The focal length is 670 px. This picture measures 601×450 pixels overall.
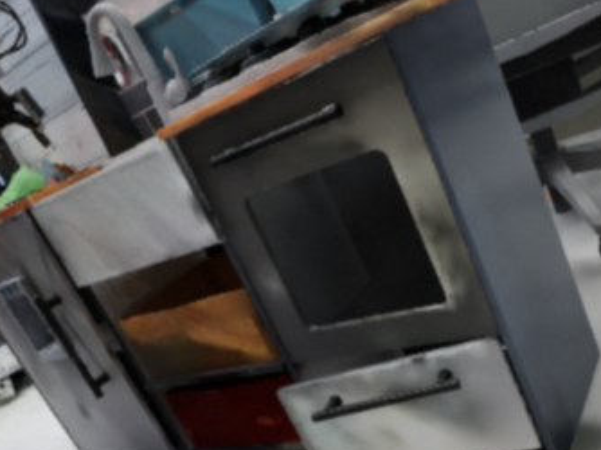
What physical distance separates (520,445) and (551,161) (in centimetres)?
86.5

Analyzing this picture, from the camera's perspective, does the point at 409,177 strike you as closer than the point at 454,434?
Yes

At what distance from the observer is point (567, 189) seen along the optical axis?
1371 mm

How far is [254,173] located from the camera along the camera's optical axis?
85.1 cm

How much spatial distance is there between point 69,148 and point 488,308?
945mm

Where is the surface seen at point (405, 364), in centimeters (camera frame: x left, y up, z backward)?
(-13.1, -17.4, -81.2)

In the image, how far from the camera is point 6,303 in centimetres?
124.3

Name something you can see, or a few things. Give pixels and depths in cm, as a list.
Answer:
- faucet [98,47]: 116.3 cm
- grey panel [427,402]: 82.0 cm
- door [387,229]: 79.2 cm

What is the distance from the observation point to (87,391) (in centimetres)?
124.9

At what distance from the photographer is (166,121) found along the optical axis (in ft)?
3.707

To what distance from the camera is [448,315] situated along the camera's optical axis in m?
0.780

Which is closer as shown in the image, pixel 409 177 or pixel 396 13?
pixel 396 13

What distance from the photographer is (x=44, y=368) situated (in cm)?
130.6

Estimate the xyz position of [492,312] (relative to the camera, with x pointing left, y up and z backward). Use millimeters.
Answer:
(-220, -100, -748)

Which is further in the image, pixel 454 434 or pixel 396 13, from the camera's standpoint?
pixel 454 434

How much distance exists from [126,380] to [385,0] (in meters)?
0.750

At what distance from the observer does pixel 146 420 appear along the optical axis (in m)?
1.171

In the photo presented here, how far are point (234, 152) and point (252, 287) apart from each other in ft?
0.687
